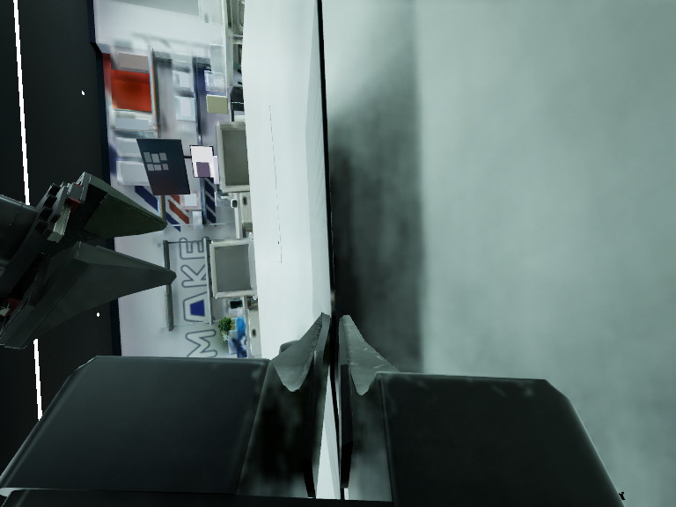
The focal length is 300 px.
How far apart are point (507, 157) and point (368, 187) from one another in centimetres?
10.5

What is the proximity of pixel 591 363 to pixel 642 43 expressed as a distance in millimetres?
76

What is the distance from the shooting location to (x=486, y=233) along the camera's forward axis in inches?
4.31

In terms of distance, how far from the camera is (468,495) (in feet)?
0.082

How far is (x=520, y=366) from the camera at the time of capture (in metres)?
0.100

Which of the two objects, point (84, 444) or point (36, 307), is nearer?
point (84, 444)

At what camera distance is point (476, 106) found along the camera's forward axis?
0.360 ft

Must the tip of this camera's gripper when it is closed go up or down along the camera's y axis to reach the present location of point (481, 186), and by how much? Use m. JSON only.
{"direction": "up", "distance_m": 0.052}

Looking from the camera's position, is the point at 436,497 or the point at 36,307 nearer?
the point at 436,497

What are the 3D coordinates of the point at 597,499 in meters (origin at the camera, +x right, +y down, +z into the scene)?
(0.021, 0.020, 0.025)

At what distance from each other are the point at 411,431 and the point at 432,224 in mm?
119

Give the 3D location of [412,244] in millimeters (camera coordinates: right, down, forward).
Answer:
(38, -5, 154)

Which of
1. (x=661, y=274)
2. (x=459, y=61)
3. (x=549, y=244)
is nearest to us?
(x=661, y=274)

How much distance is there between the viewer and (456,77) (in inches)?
4.66

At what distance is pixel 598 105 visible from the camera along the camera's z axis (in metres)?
0.074

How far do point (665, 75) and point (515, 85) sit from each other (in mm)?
38

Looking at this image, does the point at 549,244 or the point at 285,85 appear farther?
the point at 285,85

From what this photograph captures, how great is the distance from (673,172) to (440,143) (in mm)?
77

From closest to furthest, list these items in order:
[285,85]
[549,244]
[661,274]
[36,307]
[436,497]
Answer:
[436,497] < [661,274] < [549,244] < [36,307] < [285,85]

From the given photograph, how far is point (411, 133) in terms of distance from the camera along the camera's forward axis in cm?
14.8

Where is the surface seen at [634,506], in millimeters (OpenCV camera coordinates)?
(71, 61, 73)

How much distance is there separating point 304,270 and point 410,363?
23.4 cm

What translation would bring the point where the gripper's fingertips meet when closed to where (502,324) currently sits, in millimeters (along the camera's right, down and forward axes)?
(59, -3, -35)

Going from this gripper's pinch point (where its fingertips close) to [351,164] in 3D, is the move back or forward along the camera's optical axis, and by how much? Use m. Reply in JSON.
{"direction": "forward", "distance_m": 0.079}

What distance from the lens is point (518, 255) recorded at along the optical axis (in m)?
0.098

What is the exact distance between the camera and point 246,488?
28mm

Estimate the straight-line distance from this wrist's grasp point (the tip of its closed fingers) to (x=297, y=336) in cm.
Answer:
32.8
